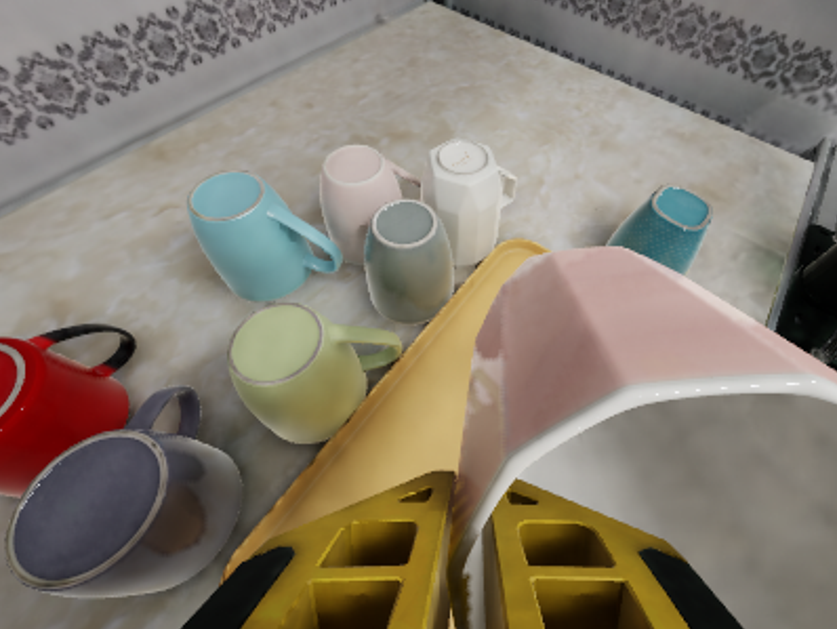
Tool tip moves 400 mm along its heading. Still short of the yellow green mug at pixel x=278, y=346 afterwards?
(A) No (B) Yes
A

i need the depth for the purple gray mug at pixel x=158, y=520
(A) 415 mm (B) 217 mm
B

What planar nudge makes the fingers point straight at the purple gray mug at pixel x=158, y=520?
(A) 169 mm to the left, 123 mm down (B) 169 mm to the left, 123 mm up (C) 169 mm to the right, 123 mm up (D) 169 mm to the right, 123 mm down
A

Would the gripper still be short of the light blue mug at pixel x=259, y=234 after advancing 430 mm in the direction it points?
(A) Yes (B) No
B

Does the yellow green mug at pixel x=278, y=346 appear on the left or right relative to the tool tip?
(A) right (B) left
B

